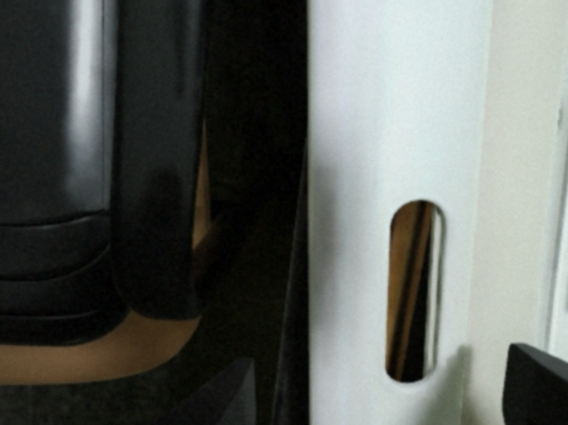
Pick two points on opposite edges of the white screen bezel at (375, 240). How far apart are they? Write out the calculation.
True span ≈ 3.2 cm
Opposite edges: (307, 240), (474, 240)
Span in pixels = 474 - 307 = 167 px
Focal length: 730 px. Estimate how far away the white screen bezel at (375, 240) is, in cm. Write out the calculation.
Distance from the camera = focal length · true span / span in pixels = 730 · 3.2 / 167 = 14.0 cm
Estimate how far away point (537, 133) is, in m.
0.139
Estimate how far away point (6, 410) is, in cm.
100.4
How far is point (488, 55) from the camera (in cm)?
13.1
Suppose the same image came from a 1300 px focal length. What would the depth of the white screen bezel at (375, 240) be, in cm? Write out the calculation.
Distance from the camera = focal length · true span / span in pixels = 1300 · 3.2 / 167 = 24.9 cm
